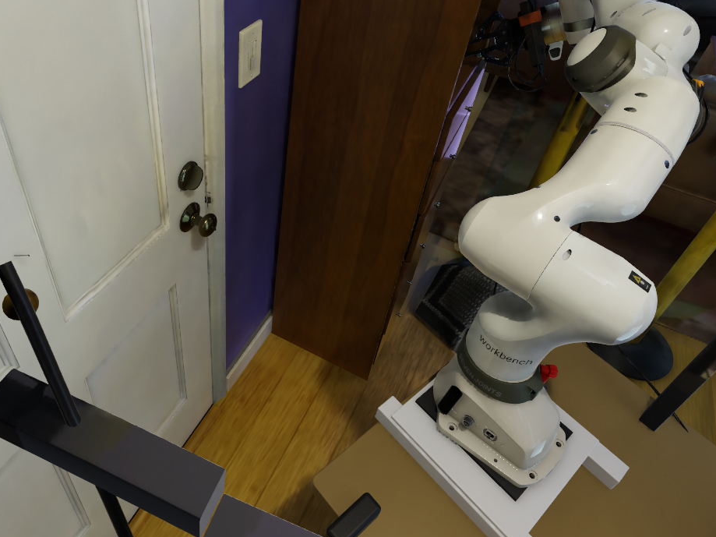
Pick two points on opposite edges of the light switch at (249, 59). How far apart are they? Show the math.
Physical size ≈ 12.3 cm
Opposite edges: (248, 82), (251, 24)
Apparent size = √((251 − 248)² + (82 − 24)²) = 58 px
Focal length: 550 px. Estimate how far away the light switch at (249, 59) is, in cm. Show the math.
Distance = focal length × physical size / apparent size = 550 × 12.3 / 58 = 116.6 cm
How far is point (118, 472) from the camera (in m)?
0.22
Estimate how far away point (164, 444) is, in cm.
23.4
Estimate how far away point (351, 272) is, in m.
1.67
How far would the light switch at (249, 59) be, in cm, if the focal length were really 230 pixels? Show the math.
Distance = focal length × physical size / apparent size = 230 × 12.3 / 58 = 48.8 cm
